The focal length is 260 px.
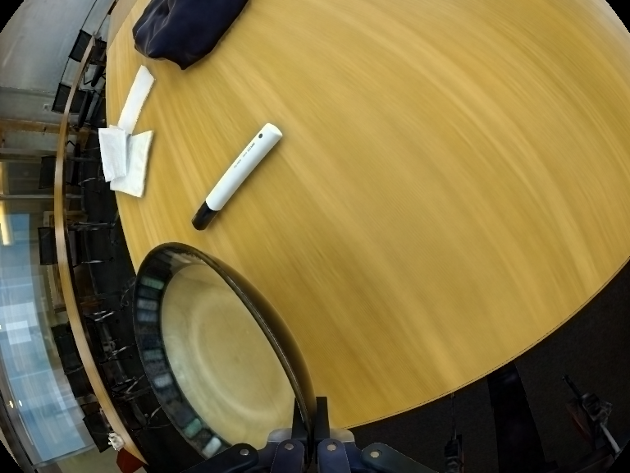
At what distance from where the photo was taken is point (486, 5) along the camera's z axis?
4.82 inches

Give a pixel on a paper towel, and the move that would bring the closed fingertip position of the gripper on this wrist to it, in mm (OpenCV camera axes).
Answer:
[131, 111], offset (-389, -369, 277)

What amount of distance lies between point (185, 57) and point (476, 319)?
455 millimetres

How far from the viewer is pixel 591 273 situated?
0.351 feet

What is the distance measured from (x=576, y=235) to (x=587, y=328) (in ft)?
3.204

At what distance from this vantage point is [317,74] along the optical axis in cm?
20.5

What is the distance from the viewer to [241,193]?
254 mm

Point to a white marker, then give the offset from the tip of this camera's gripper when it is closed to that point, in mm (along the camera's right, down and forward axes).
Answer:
(229, 188), offset (-83, -150, 111)

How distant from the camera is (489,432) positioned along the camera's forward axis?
0.693 m

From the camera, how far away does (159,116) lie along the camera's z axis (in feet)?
1.144

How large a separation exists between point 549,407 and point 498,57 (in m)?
1.246

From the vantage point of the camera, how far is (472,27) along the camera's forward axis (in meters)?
0.134

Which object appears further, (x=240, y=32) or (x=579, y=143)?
(x=240, y=32)

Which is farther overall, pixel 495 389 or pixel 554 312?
pixel 495 389

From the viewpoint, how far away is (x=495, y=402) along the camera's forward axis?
0.364 meters

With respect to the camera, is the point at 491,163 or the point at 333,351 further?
the point at 333,351

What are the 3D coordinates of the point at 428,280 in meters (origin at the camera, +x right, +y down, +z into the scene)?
(0.082, 0.032, 0.172)

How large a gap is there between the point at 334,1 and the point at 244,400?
39.8 centimetres

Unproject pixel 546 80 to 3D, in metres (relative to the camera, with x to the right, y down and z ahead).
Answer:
(0.175, -0.117, 0.112)
